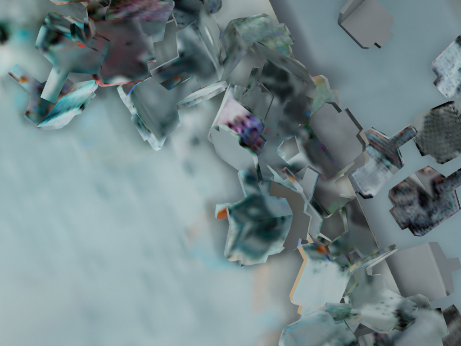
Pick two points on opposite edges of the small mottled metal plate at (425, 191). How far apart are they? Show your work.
Physical span ≈ 2.1 cm
Opposite edges: (413, 173), (445, 219)
Span in pixels = sqrt((445 - 413)^2 + (219 - 173)^2) = 56 px
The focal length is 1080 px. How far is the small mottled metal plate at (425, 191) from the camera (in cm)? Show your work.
Distance from the camera = focal length * physical span / span in pixels = 1080 * 2.1 / 56 = 40.5 cm
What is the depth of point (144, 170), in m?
0.35
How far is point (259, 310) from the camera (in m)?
0.35
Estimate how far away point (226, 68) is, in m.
0.36
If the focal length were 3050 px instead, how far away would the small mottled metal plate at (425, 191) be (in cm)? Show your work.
Distance from the camera = focal length * physical span / span in pixels = 3050 * 2.1 / 56 = 114.4 cm
